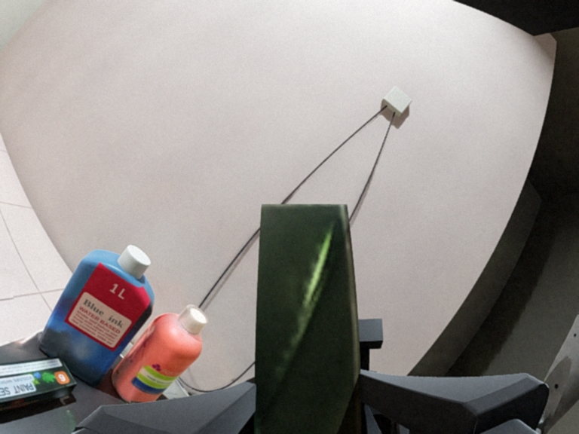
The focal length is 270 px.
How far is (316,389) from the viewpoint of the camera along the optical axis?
7.3 cm

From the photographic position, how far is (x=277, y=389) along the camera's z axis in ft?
0.241

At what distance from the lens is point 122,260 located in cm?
25.0

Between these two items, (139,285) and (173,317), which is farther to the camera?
(173,317)

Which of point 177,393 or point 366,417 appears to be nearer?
point 366,417

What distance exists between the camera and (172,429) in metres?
0.028

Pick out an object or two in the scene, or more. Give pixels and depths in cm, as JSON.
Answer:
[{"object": "large coral paint bottle", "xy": [159, 359], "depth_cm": 27.1}, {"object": "long dark box", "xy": [303, 356], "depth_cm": 7.9}, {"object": "large blue ink bottle", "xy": [92, 333], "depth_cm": 23.5}]

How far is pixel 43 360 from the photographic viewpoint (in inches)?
7.04

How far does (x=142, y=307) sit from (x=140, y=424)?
0.906 feet

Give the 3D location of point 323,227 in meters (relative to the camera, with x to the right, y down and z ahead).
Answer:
(0.013, 0.004, 0.102)

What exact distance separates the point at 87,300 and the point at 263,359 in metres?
0.269

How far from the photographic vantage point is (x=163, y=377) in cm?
27.6

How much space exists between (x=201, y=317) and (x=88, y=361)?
0.170m

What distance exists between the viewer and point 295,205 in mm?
106

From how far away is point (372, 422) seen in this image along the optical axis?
0.229 ft

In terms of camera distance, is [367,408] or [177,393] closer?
[367,408]

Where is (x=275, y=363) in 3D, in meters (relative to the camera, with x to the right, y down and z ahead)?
(-0.005, 0.047, 0.078)

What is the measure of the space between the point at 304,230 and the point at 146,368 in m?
0.315
